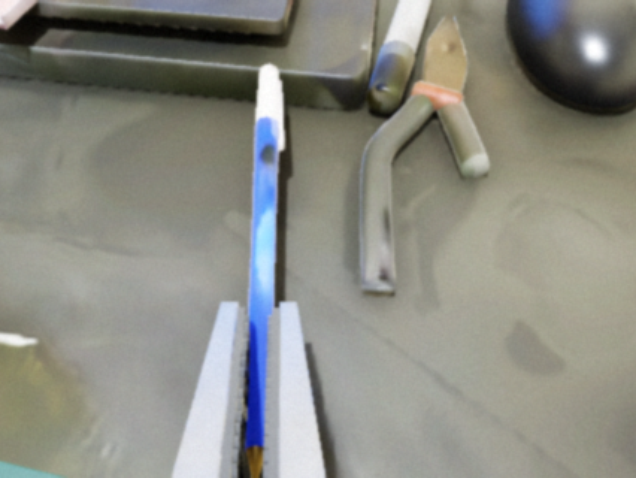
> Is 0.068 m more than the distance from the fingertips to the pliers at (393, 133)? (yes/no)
no
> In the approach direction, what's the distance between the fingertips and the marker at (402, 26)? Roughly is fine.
approximately 0.16 m
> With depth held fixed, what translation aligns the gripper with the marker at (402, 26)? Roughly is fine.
right: 0.06 m, up: 0.06 m
